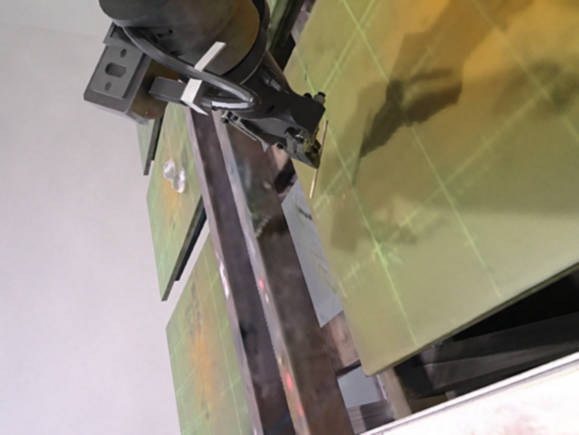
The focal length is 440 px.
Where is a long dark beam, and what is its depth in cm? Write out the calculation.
Pixel: (282, 303)
Edge pixels: (256, 281), (300, 267)
Size in the image = sqrt((300 - 256)^2 + (281 - 267)^2) = 46 px
Actual size ≈ 6.3 cm
Distance from the camera = focal length * actual size / size in the image = 440 * 6.3 / 46 = 60.3 cm
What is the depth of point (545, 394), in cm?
26.2
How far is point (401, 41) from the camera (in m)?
0.404
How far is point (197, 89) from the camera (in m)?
0.216
